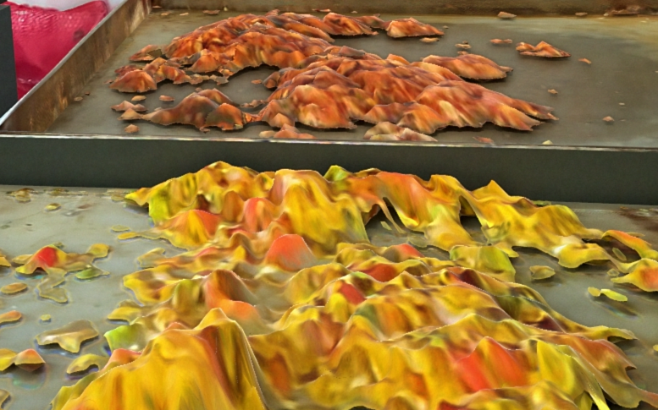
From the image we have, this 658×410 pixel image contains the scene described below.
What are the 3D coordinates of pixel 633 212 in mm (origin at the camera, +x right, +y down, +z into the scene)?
(150, 4, 686)

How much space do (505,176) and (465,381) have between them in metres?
0.217

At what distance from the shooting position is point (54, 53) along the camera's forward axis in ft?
5.626

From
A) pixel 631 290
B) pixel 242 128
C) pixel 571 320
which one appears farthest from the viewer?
pixel 242 128

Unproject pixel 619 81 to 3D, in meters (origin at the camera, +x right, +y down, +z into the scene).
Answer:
(0.190, -0.081, 0.911)

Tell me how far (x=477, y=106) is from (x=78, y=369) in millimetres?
367

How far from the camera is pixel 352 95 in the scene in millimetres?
831

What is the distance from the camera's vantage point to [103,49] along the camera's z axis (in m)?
0.966

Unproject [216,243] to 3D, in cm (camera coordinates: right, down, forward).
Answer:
(-5.3, 1.8, 64.2)

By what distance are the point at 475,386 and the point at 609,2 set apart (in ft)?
2.210

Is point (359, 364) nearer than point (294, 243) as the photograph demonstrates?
Yes

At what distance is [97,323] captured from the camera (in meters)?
0.568

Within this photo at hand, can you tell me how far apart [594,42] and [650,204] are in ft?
1.122

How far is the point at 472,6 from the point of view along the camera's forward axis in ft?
3.659

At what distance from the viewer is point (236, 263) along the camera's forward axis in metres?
0.616

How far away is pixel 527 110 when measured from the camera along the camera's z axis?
0.828 meters

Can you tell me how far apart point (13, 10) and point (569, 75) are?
983 millimetres

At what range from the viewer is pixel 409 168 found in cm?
69.9

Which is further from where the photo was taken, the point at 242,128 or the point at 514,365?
the point at 242,128

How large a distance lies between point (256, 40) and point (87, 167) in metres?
0.273

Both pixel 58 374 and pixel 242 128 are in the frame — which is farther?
pixel 242 128

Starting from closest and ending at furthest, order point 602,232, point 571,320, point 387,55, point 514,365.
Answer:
1. point 514,365
2. point 571,320
3. point 602,232
4. point 387,55

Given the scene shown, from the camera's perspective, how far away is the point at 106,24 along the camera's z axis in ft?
3.211
